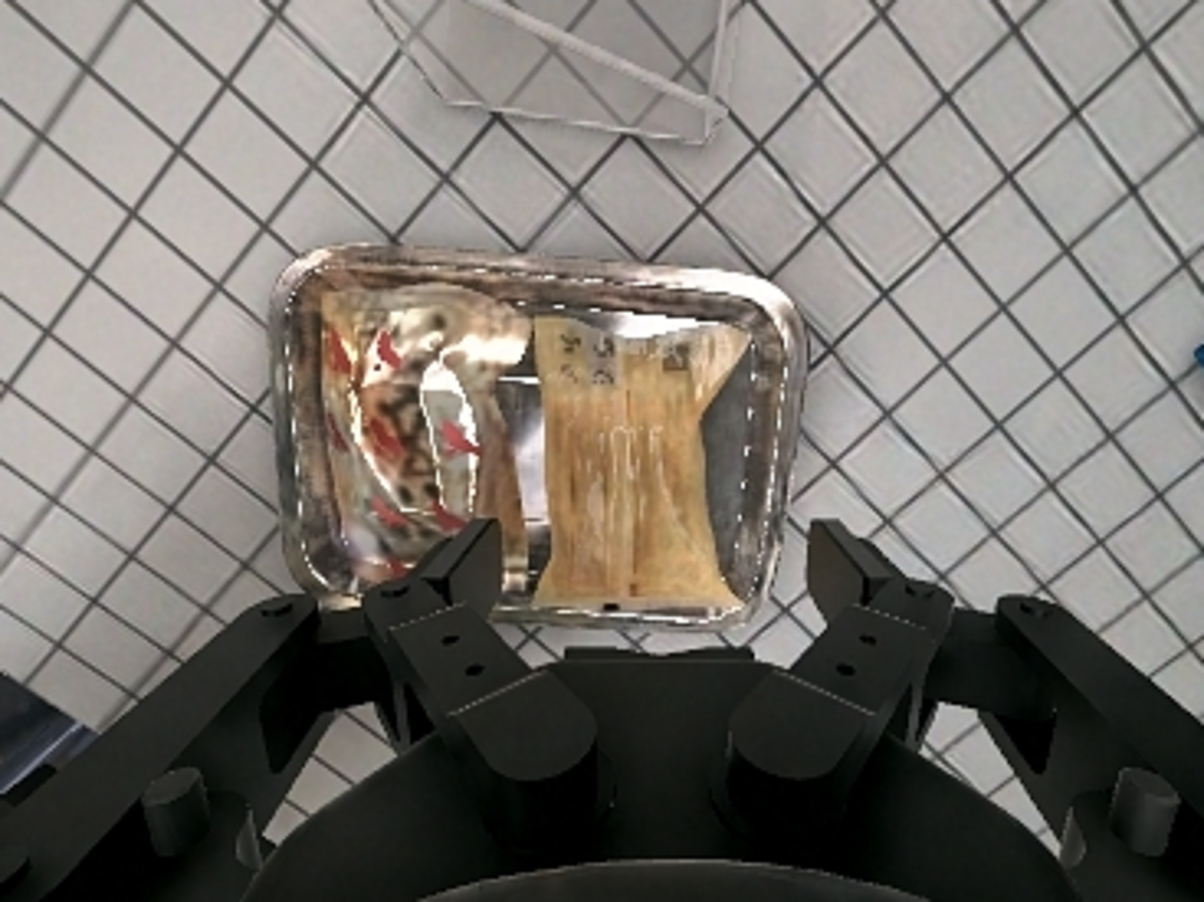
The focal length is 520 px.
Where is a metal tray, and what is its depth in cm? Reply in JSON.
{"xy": [739, 411], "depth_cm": 27.0}
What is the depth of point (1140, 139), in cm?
24.9
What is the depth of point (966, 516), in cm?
29.0
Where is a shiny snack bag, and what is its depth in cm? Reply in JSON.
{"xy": [405, 401], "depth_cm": 24.2}
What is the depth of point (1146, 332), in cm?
26.9
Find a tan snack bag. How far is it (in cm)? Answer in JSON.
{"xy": [628, 552], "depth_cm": 25.4}
